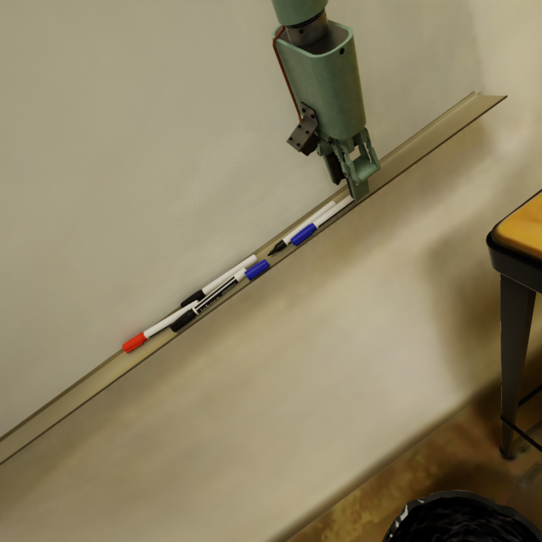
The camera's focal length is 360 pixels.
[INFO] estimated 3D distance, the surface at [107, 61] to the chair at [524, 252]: 51.9 cm
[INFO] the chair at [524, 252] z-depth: 41.7 cm
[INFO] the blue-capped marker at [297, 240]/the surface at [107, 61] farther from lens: the blue-capped marker at [297, 240]
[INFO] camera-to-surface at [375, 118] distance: 53.6 cm
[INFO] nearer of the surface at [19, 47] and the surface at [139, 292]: the surface at [19, 47]
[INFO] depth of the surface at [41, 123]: 40.6 cm
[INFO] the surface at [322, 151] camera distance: 46.6 cm
